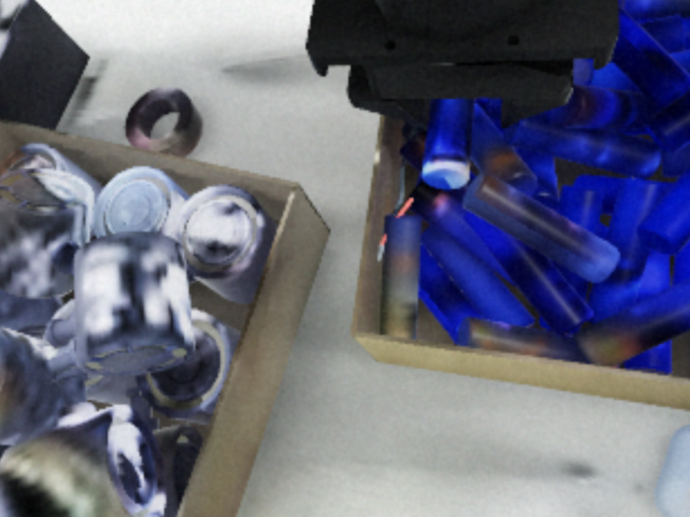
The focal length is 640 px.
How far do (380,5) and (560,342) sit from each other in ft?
0.560

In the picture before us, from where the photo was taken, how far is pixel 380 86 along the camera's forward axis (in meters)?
0.239

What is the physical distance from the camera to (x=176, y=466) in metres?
0.303

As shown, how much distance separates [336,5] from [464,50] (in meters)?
0.051

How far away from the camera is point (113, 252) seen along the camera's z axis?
0.899 ft

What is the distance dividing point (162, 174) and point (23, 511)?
0.585 feet

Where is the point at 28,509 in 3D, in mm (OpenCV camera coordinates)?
(-126, 99, 247)

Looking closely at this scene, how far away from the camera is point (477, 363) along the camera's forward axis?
0.953 feet

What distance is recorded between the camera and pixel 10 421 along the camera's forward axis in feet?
0.906

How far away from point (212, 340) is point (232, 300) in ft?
0.181

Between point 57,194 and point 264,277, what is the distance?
12.3 cm

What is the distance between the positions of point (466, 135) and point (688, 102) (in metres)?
0.093

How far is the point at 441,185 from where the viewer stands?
32.0 centimetres

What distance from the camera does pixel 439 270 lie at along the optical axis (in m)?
0.335

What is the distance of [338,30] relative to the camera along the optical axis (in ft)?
0.749

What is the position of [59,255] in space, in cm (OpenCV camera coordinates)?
(-14.7, -0.2, 31.3)

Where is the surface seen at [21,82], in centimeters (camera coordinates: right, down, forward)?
(-21.8, -11.9, 39.9)

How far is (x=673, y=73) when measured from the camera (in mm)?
299
